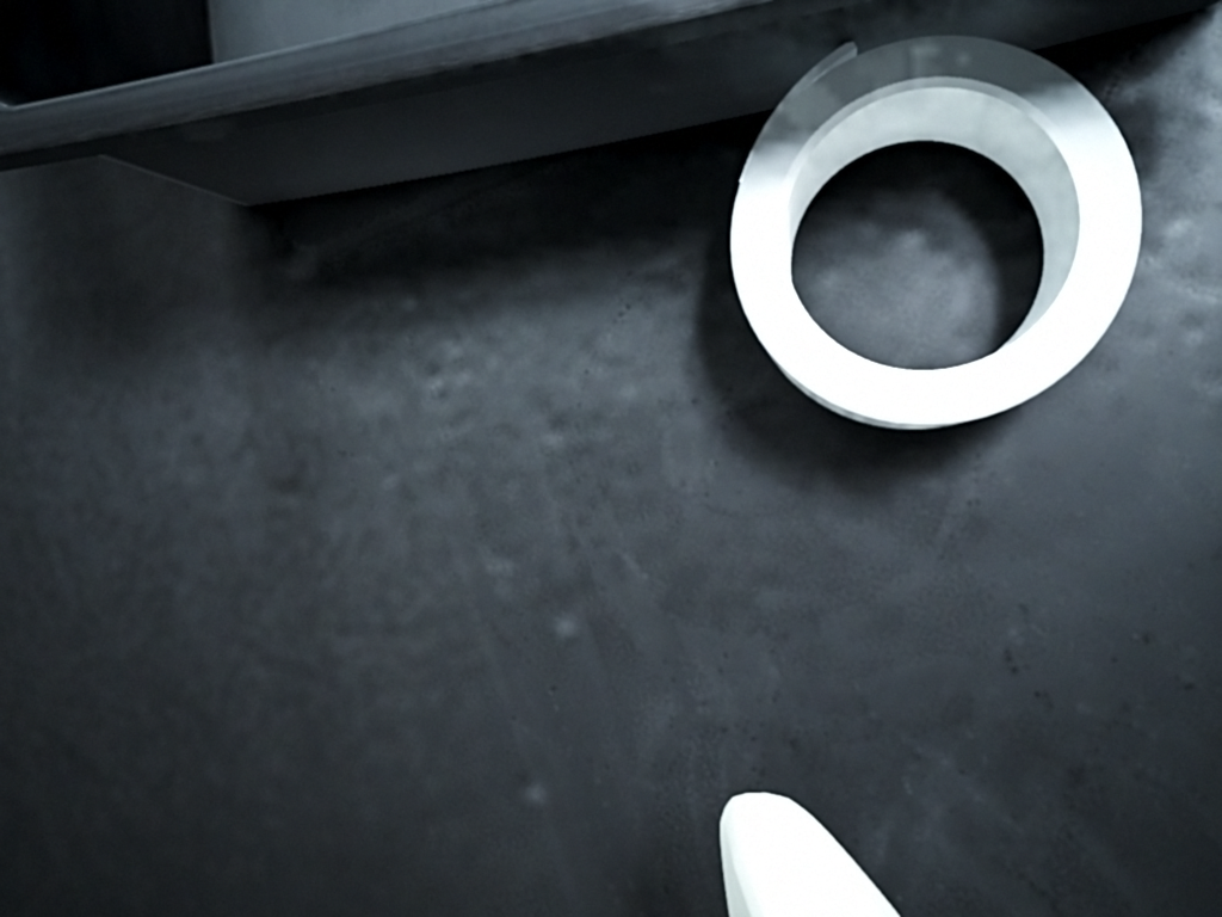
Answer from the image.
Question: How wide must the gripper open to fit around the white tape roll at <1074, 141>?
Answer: About 47 mm.

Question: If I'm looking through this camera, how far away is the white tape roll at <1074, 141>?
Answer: About 106 mm.

